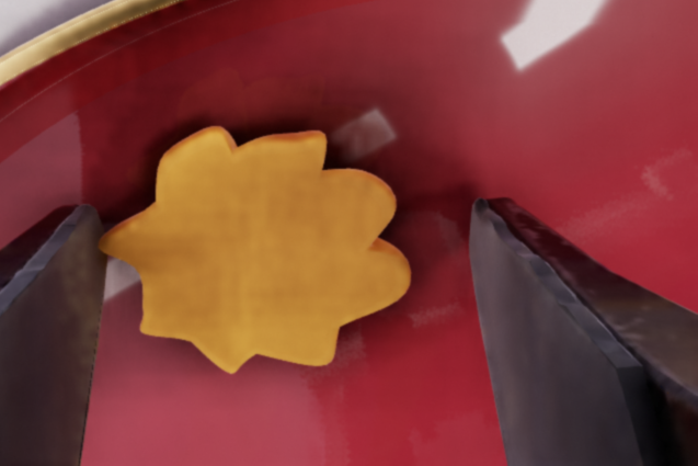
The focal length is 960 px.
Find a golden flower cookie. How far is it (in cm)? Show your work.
Position in the image: (258, 235)
Edges: (157, 172), (345, 323)
Size in pixels = √((345 - 157)² + (323 - 172)²) = 241 px
Actual size ≈ 3.8 cm
Distance = focal length · actual size / size in pixels = 960 · 3.8 / 241 = 15.1 cm
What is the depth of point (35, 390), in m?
0.115
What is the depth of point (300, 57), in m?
0.146
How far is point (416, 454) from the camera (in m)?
0.183
